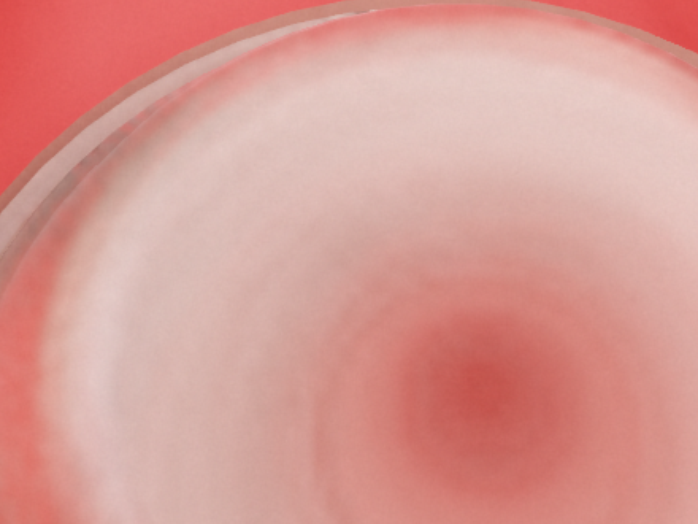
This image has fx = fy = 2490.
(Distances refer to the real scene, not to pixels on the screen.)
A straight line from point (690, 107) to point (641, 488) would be 4.6 cm long.
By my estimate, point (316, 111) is 28.3 cm from the camera.
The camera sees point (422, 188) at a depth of 28.0 cm.
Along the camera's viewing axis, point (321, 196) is 27.9 cm out.
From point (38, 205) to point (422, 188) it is 6.7 cm.
